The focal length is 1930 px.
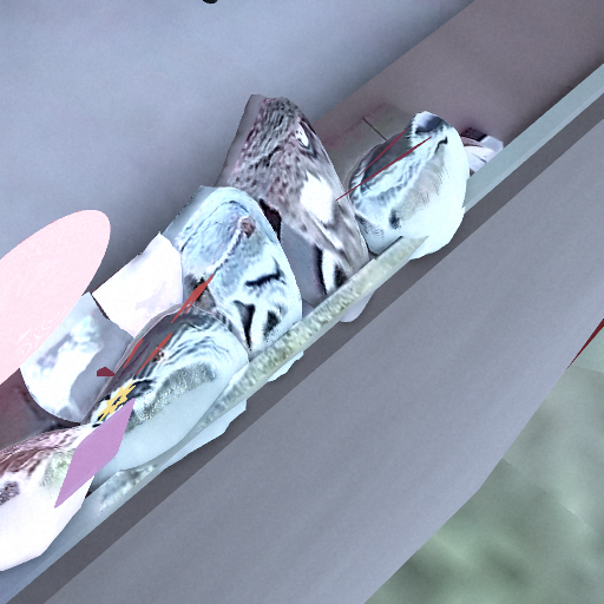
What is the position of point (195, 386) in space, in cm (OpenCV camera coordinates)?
(-14.1, 11.1, 253.8)

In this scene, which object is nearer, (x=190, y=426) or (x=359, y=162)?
(x=190, y=426)

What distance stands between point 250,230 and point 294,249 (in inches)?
2.81

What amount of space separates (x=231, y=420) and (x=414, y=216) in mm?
437

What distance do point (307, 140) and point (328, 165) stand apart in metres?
0.05

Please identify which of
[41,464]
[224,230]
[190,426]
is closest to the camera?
[41,464]

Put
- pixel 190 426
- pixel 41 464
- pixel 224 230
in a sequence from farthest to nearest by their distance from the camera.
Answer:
1. pixel 224 230
2. pixel 190 426
3. pixel 41 464

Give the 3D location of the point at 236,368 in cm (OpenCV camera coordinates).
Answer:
(-8.8, 9.0, 260.1)

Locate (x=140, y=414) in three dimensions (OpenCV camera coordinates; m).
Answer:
(-0.208, 0.145, 2.486)

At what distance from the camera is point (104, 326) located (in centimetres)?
261.0

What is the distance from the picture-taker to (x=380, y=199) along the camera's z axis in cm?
280.1

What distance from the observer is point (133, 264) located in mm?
2686

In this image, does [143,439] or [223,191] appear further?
[223,191]

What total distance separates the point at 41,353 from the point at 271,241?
1.199 ft

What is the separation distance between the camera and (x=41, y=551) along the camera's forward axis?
2362mm

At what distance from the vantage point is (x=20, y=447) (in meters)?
2.42

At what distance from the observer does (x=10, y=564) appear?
234.2cm

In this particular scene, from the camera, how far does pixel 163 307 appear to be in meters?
2.65

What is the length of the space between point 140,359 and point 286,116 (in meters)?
0.45

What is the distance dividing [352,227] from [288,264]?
0.416 feet

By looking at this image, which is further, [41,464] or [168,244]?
[168,244]

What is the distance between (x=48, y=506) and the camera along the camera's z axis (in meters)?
2.35

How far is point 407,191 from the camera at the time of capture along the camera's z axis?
110.53 inches
